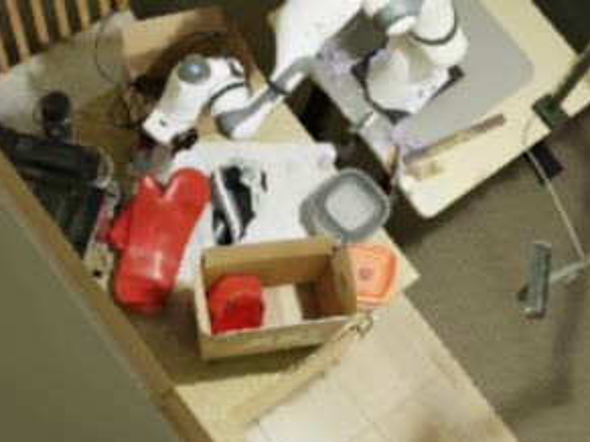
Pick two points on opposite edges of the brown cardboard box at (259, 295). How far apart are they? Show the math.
True size ≈ 36.7 cm
Opposite edges: (193, 305), (354, 283)
Size in the image = √((354 - 193)² + (305 - 283)²) = 162 px
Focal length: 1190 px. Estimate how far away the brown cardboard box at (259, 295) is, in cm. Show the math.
Distance = focal length × true size / size in the image = 1190 × 36.7 / 162 = 269.6 cm
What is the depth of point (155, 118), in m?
2.557
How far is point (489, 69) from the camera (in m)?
3.168
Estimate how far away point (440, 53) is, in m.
2.691
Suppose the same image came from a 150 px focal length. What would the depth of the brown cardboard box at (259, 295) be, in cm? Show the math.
Distance = focal length × true size / size in the image = 150 × 36.7 / 162 = 34.0 cm
